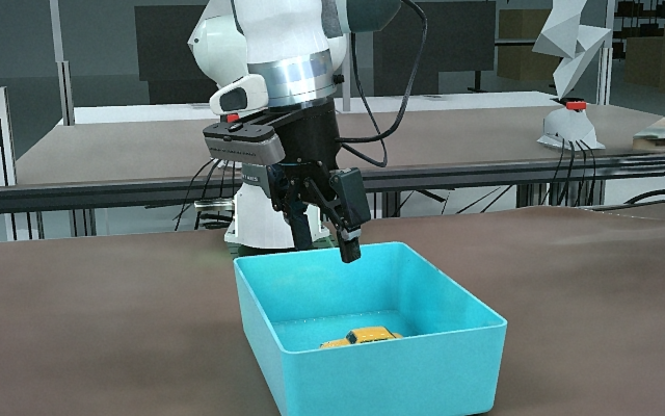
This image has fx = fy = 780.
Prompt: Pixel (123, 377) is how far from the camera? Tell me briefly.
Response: 0.93 metres, roughly.

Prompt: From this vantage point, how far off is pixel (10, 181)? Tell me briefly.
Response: Roughly 2.06 metres from the viewpoint.

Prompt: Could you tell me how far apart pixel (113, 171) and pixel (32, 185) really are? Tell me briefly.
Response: Close to 0.24 metres.

